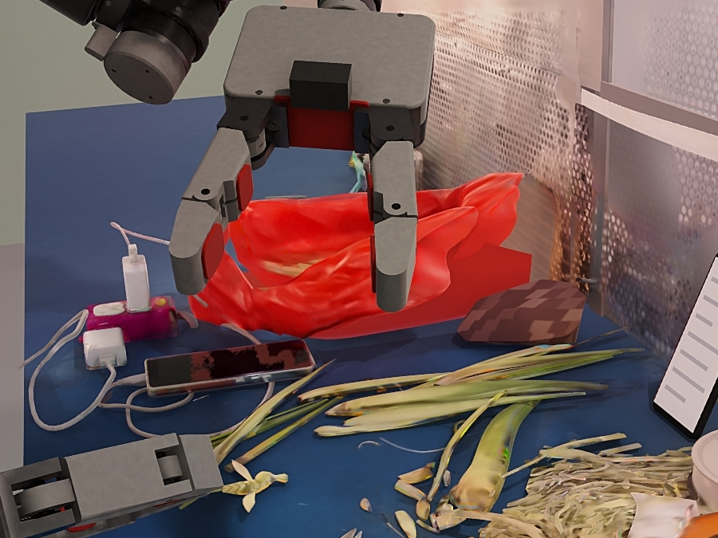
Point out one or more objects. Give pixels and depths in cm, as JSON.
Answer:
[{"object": "black smartphone", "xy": [203, 378], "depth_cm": 112.0}, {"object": "brown checkered block", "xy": [538, 309], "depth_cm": 119.6}, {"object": "long pale husk", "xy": [258, 415], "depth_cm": 104.6}]

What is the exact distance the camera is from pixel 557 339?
1.179m

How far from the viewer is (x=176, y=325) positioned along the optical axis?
126.4cm

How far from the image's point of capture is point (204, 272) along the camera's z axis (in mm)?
707

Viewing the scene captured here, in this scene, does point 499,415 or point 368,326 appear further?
point 368,326

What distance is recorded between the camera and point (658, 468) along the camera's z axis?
910 mm

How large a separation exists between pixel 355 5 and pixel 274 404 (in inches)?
15.49

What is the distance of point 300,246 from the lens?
1.391m

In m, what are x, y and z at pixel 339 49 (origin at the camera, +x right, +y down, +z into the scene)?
(-0.014, -0.161, 0.827)

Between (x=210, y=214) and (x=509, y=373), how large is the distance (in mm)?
482

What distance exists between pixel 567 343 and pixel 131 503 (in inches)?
25.56

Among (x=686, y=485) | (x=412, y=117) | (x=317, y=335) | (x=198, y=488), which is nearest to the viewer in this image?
(x=198, y=488)

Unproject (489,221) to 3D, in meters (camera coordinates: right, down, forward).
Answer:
(0.137, -0.050, 1.184)

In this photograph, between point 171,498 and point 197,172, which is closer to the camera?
point 171,498

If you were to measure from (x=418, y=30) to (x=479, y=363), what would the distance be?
0.415 metres

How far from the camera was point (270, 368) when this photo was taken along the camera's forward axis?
1137 mm

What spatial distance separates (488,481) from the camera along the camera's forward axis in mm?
883

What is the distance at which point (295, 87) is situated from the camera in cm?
76.9
